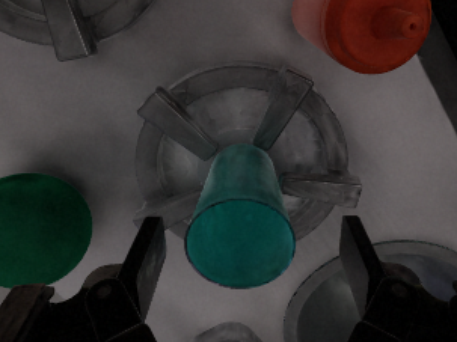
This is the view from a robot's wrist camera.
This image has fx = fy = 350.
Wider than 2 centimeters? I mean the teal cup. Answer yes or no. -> Yes.
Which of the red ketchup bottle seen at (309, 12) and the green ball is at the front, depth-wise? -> The red ketchup bottle.
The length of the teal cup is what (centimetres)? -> 6.7 centimeters.
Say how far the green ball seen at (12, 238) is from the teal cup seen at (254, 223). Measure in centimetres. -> 12.3 centimeters.
